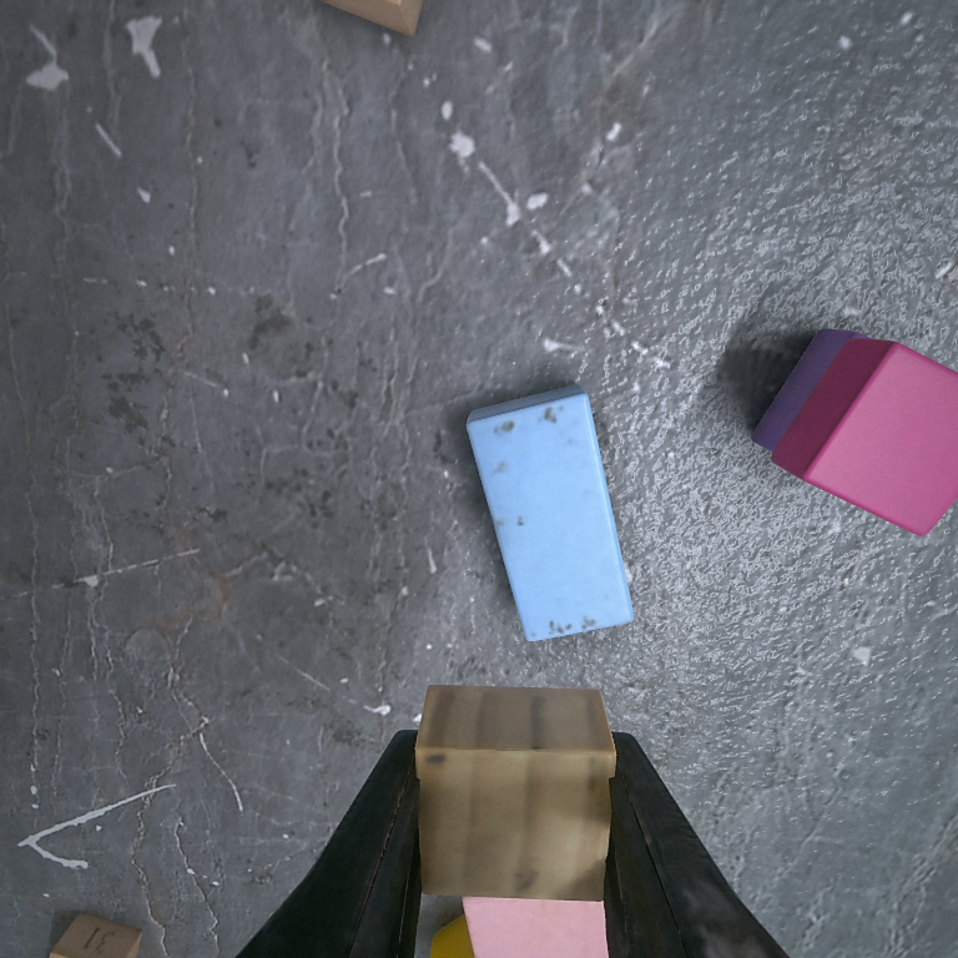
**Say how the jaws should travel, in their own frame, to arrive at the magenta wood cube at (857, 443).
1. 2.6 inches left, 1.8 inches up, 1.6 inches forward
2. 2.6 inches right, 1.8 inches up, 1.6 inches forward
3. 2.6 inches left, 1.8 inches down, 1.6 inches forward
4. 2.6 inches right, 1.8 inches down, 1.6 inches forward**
2. 2.6 inches right, 1.8 inches up, 1.6 inches forward

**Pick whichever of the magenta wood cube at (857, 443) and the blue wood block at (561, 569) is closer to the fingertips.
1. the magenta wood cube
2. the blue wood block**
2. the blue wood block

